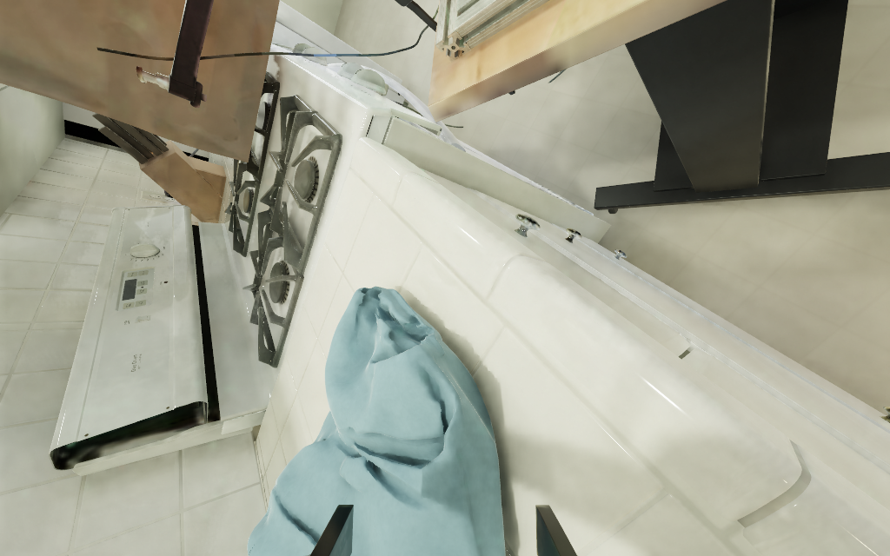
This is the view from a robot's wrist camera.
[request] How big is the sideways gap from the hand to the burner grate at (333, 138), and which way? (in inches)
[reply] About 6.0 inches left, I think.
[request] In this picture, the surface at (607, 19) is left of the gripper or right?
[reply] right
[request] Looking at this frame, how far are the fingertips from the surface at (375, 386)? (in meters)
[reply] That's about 0.081 meters.
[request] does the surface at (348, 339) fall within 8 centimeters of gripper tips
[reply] No
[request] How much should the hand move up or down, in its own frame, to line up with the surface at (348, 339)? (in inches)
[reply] Shift 3.0 inches up.
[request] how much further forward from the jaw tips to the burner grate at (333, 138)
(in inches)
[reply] 8.7 inches forward.
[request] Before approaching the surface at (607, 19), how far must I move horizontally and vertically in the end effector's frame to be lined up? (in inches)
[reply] It's 5.9 inches right and 14.4 inches up.
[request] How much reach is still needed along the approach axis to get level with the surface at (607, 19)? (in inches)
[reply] Looks like 3.3 inches.
